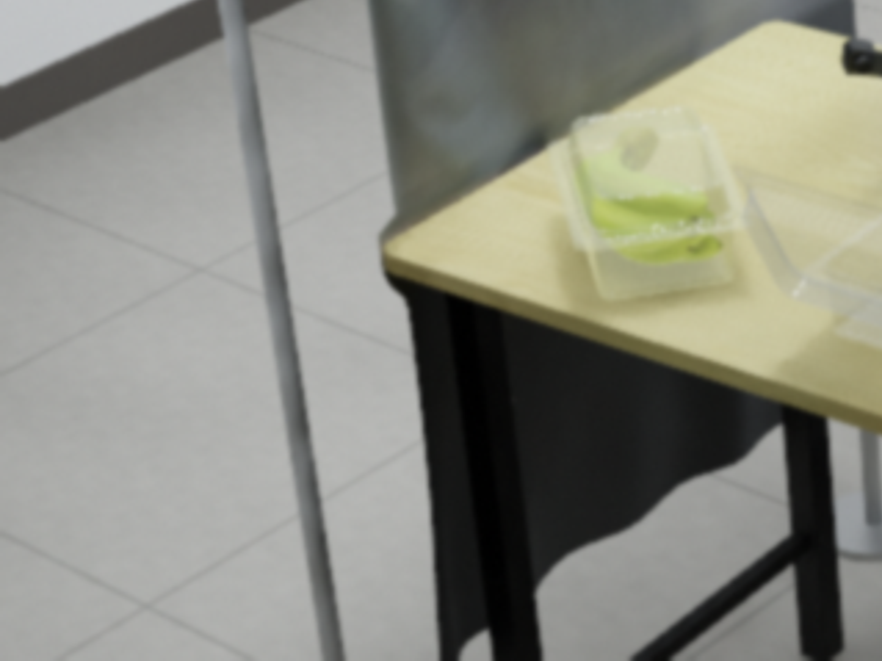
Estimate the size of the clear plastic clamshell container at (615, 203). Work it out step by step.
True span ~ 15.5 cm
Edge pixels: (564, 213), (735, 187)
Span in pixels = sqrt((735 - 564)**2 + (213 - 187)**2) = 173 px
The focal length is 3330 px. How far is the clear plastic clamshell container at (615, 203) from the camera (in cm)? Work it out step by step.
Depth = focal length * true span / span in pixels = 3330 * 15.5 / 173 = 298.4 cm
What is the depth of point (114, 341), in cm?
451.3
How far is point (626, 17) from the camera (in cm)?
325.9
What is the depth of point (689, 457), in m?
3.61
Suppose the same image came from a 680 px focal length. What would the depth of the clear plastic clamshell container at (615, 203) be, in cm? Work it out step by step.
Depth = focal length * true span / span in pixels = 680 * 15.5 / 173 = 60.9 cm
